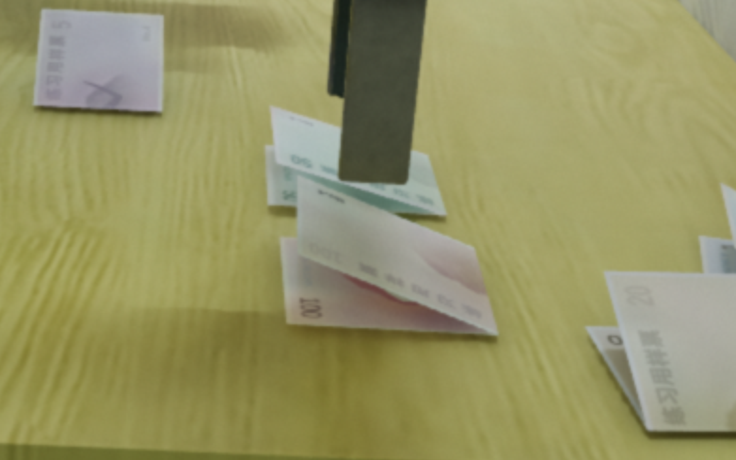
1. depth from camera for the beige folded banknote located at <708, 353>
561 millimeters
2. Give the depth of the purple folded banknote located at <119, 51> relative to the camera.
785 millimeters
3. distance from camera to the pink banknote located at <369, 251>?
602 millimeters
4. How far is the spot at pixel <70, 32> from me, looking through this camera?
789 millimeters
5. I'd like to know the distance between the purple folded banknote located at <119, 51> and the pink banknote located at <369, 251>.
236 millimeters
